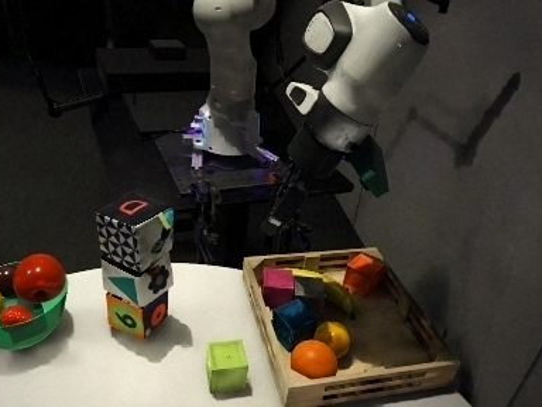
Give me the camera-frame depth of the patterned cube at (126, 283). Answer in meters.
0.697

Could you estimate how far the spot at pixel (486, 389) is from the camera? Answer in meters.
1.452

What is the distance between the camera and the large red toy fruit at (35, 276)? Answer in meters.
0.689

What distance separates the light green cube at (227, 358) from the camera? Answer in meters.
0.689

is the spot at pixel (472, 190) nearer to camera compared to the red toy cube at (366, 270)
No

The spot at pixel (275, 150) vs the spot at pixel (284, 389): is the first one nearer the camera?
No

